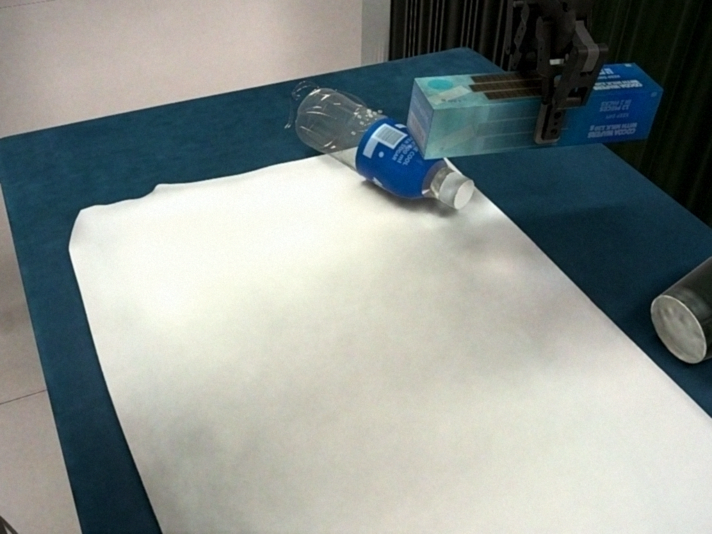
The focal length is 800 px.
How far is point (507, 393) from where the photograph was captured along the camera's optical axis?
601mm

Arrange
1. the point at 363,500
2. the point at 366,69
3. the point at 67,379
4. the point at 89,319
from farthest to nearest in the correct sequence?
the point at 366,69, the point at 89,319, the point at 67,379, the point at 363,500

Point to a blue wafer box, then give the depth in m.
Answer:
(488, 117), 0.658 m

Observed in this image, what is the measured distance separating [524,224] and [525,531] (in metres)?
0.336

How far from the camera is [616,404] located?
59.9cm

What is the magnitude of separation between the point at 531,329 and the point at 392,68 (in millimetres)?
477

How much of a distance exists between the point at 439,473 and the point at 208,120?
52.3 cm

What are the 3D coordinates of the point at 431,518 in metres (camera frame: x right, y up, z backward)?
(0.049, -0.162, -0.519)

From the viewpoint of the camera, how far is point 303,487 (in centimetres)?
53.4

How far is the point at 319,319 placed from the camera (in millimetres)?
657

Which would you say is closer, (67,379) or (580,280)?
(67,379)

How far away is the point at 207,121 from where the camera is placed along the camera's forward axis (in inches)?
35.66

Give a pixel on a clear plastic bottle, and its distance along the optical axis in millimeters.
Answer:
(355, 123), 790 millimeters

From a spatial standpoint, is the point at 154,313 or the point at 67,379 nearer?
the point at 67,379

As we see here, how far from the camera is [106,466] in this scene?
0.551 m

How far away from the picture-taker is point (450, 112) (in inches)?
25.41

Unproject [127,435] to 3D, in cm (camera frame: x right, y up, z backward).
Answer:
(-16.1, -11.9, -56.7)

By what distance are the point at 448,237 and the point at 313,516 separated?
1.046 feet

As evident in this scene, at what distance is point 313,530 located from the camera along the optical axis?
0.510m
